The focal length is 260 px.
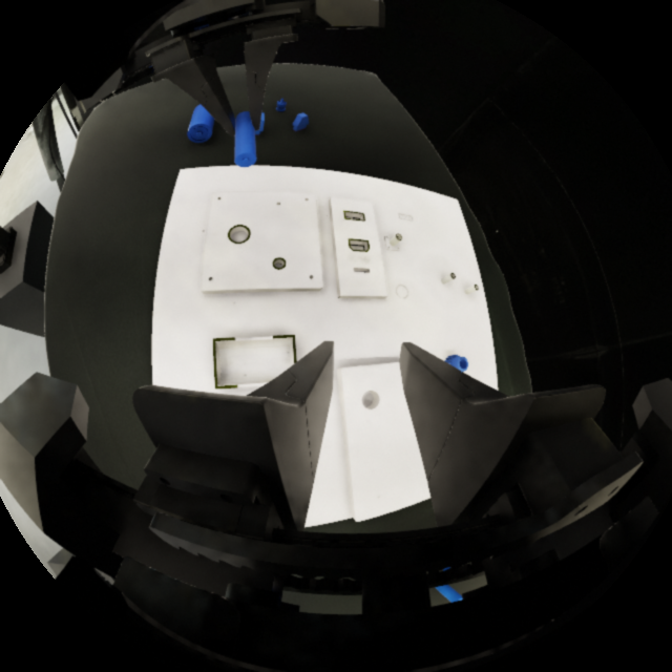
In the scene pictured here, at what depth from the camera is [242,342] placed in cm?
19.7

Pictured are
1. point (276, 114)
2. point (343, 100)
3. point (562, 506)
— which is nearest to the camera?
point (562, 506)

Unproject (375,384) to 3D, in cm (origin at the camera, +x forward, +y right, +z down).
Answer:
(22.3, 3.5, 4.3)

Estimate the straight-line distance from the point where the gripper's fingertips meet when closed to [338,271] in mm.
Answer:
144

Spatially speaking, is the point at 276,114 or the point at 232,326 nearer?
the point at 232,326

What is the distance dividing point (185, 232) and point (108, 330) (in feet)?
0.400

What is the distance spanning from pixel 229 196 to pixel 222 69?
38.2cm

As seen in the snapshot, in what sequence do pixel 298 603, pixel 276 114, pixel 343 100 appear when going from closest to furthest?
pixel 298 603 < pixel 276 114 < pixel 343 100

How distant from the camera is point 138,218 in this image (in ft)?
0.650

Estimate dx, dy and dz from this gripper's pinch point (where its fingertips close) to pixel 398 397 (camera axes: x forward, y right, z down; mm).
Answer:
(118, 44, 49)

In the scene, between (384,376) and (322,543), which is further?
(384,376)

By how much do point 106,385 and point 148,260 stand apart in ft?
0.419

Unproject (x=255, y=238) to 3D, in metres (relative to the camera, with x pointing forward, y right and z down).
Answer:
(0.218, -0.074, -0.090)

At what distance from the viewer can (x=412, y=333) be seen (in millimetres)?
258

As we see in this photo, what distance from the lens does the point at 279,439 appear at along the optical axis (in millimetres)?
42

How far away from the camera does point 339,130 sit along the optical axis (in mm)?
294

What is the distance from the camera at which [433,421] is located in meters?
0.072

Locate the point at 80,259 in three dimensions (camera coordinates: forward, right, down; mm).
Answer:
(171, -280, -83)

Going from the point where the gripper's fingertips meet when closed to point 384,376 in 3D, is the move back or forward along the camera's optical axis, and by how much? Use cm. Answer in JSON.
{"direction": "forward", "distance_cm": 11.7}

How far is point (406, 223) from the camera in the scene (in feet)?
0.929

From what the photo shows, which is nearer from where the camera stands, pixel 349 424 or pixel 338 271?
pixel 349 424

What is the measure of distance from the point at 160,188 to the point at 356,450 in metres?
0.346

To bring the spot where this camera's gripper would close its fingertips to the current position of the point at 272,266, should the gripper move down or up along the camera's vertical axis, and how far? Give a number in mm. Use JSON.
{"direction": "up", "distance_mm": 70}

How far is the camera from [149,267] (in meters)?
0.198

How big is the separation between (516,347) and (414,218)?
23.6 centimetres

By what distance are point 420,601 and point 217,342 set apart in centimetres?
20.1

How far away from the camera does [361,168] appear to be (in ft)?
0.947
